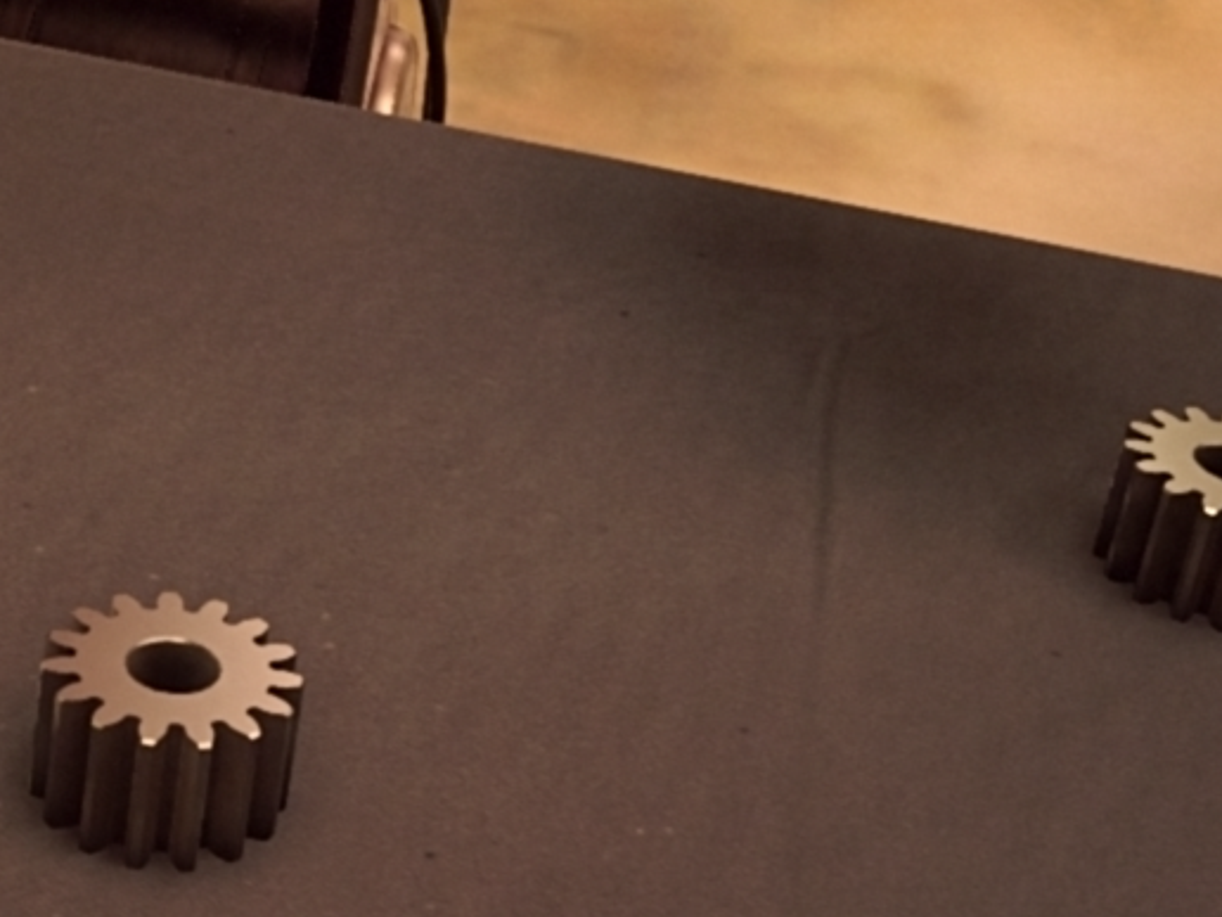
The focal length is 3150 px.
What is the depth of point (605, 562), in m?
0.595
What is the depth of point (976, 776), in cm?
54.8
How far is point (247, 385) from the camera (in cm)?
63.9
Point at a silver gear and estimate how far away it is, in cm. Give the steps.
Location: (176, 733)
Endpoints: (35, 714), (293, 751)
Apparent span = √((293 − 35)² + (751 − 714)²) = 261 px
Actual span ≈ 4.2 cm
Depth = focal length × actual span ÷ apparent span = 3150 × 4.2 ÷ 261 = 50.7 cm
